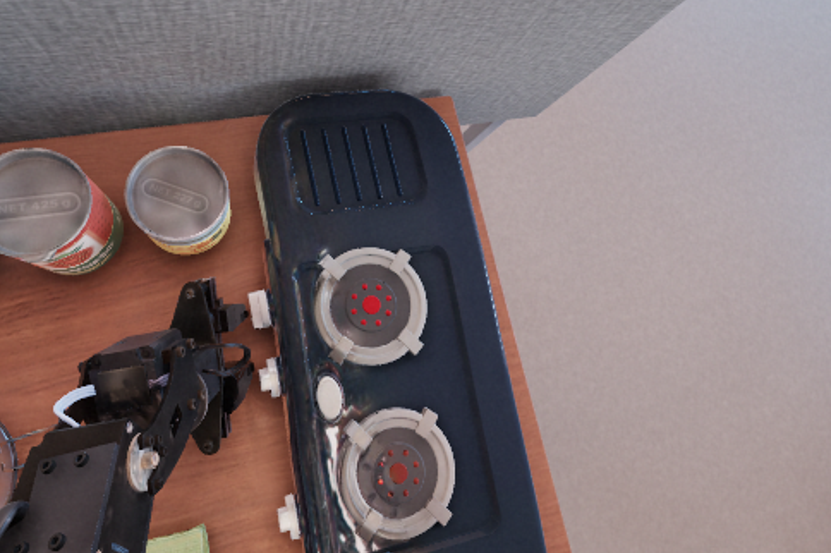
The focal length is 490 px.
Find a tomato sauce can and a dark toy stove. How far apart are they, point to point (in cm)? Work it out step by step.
Tomato sauce can: at (105, 241), depth ≈ 33.1 cm
Dark toy stove: at (363, 208), depth ≈ 36.2 cm
Gap in the image plane ≈ 17.7 cm
Depth gap = 36.2 - 33.1 = 3.1 cm
Total distance = √(gap in the image plane² + depth gap²) = √(17.7² + 3.1²) = 18.0 cm
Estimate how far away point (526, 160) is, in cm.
128.7
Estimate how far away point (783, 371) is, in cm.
130.2
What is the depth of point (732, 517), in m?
1.185
